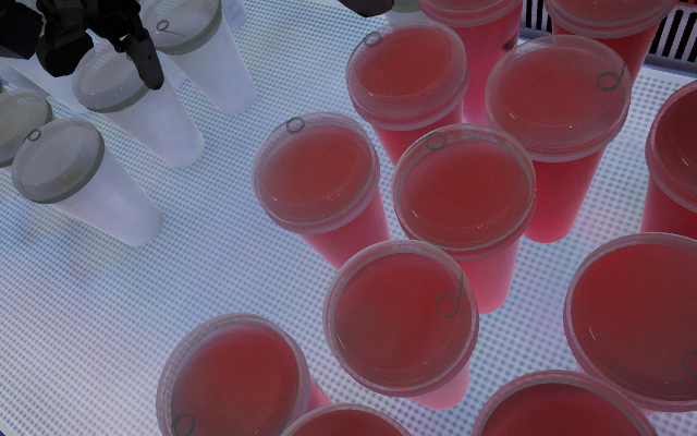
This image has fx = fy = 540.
How far would I have to move to get from the red cup @ (374,331) to the white cup @ (45,172) in a straight line in centimeters? Just the number. Answer: 36.7
Along the viewing direction, how far away is the red cup @ (374,331) in centimeters? Just the number. Answer: 30.4
Guess how far the white cup @ (45,172) is from the lens. Answer in centimeters. Just the number. Answer: 49.9
Which sits closer to the camera, the spot at (576,159) or the spot at (143,223), in this frame? Answer: spot at (576,159)
I want the one farther from the camera, the spot at (239,5) or the spot at (484,311). Answer: spot at (239,5)
Not the pixel distance, the real one: how far is the spot at (484,311) from the spot at (535,226) in centimeters? Just the number. Answer: 8.7
